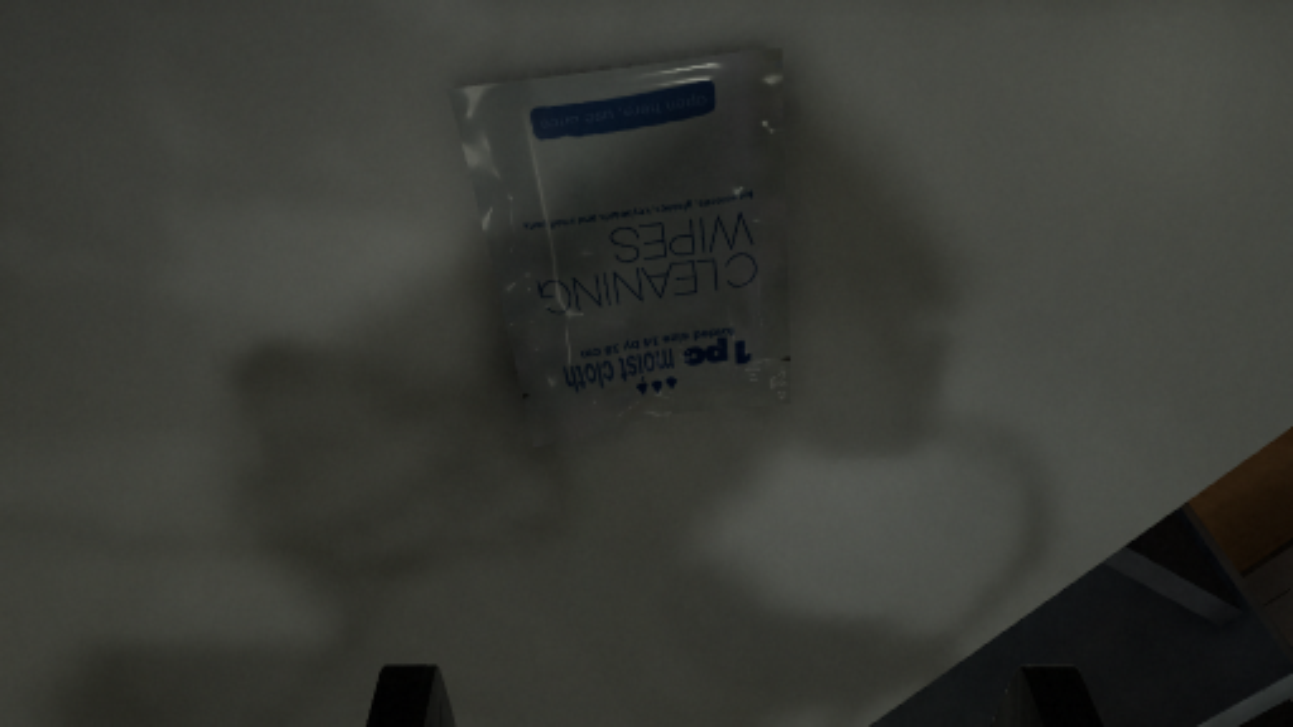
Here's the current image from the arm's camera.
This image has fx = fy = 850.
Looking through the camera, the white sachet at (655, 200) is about 16 cm away.
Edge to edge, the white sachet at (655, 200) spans 6 cm.
